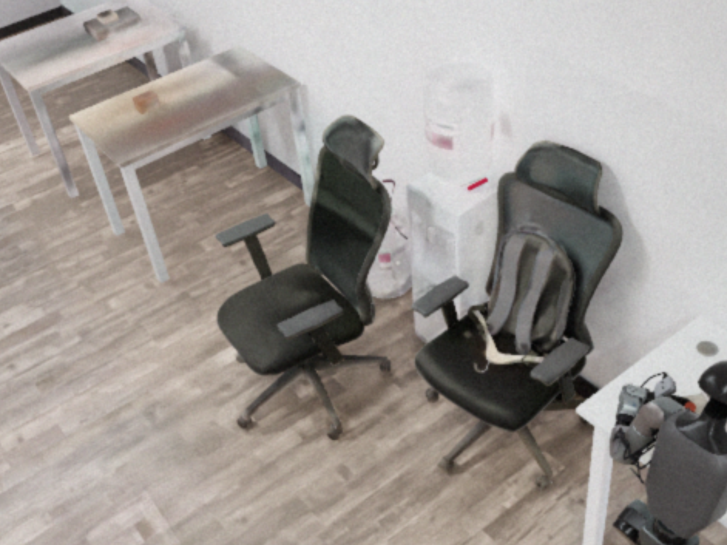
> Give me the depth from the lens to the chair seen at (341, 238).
353 cm
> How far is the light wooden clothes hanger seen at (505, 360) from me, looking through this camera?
326 cm
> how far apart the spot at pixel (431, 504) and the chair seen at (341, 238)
108 cm
